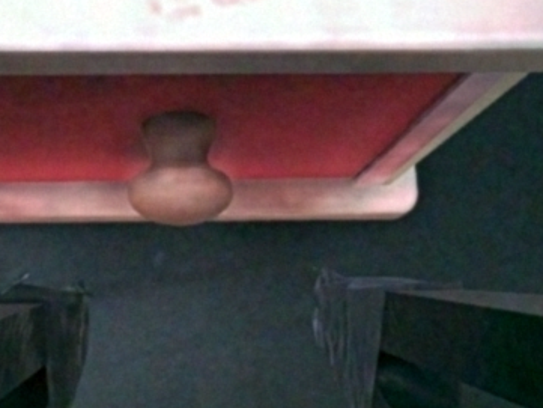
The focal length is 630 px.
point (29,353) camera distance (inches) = 3.2
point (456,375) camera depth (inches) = 3.2
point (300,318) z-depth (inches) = 7.9
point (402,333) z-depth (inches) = 3.7
